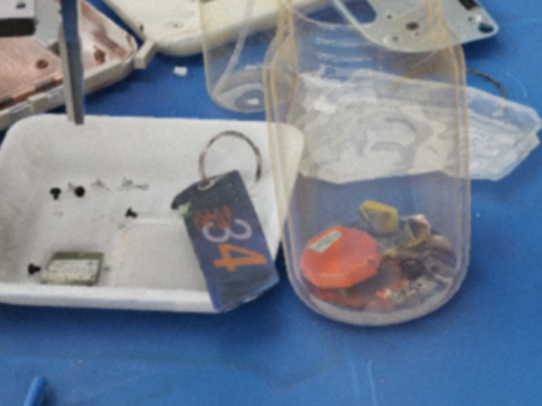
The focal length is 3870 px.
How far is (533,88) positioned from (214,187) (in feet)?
0.52

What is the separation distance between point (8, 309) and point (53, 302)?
0.89 inches

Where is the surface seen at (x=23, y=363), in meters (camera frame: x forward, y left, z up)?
(1.547, 0.099, -0.064)

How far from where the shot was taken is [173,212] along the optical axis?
5.321ft

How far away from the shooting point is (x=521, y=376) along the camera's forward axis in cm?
151.5

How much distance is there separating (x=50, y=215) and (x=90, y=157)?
4.0 cm

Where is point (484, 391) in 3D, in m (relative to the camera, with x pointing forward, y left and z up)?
(1.509, -0.083, -0.074)

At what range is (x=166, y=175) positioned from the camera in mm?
1645

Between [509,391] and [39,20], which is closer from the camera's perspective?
[509,391]

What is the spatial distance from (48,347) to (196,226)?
0.277ft

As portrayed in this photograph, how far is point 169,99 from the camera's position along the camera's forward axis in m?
1.70

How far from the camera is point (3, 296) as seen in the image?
61.67 inches

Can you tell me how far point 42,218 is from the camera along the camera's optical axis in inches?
63.99

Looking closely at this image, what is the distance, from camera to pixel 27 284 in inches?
61.30

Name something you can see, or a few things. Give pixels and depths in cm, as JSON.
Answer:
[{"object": "blue key tag", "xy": [227, 260], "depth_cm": 155.6}, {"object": "clear jar", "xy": [360, 179], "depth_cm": 149.9}]

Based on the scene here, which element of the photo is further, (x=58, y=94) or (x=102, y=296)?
(x=58, y=94)

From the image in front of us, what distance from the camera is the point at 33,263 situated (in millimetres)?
1599
